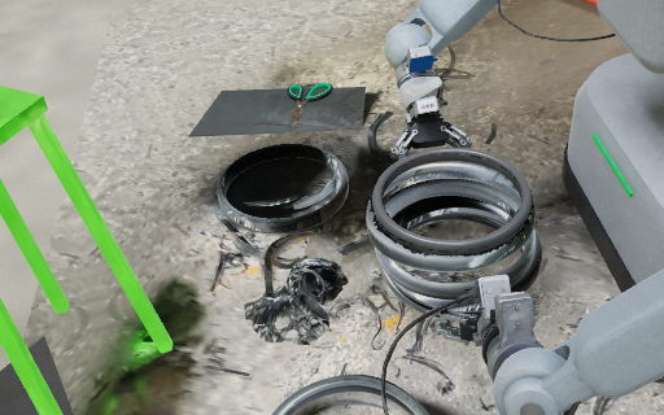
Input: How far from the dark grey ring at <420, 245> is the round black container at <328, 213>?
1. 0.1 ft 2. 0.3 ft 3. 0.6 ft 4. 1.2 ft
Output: 4
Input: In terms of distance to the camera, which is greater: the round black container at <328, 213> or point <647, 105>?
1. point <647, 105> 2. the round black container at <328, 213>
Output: 2
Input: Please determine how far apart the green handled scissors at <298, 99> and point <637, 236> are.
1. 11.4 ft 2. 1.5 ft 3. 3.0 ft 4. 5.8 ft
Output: 3
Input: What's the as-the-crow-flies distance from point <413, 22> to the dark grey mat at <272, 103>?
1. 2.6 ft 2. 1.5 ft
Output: 2
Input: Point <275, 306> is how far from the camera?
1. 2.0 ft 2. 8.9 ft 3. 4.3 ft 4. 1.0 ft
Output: 3
